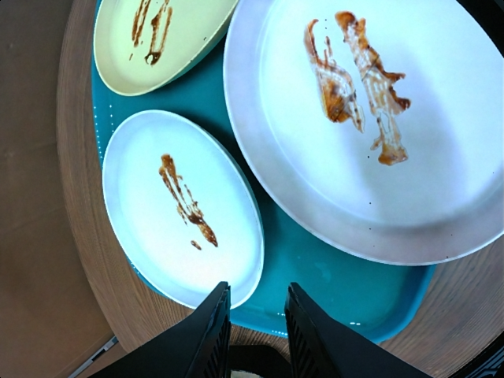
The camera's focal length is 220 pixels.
How far do the fingertips need to slide left or right to match up with the spot at (429, 94), in inches? -> 3.2 in to the right.
How much space is there between your fingertips and the spot at (468, 258), in inches? -> 6.1 in.
how far forward must the claw go to be level with the spot at (147, 227)
[inches] -> 4.3 in.
Could you tell me how far to the left or right the spot at (147, 227) is from the fingers, in inches? -> 4.5 in to the left.
Find the depth of the spot at (429, 94). [inches] -> 2.8 in.
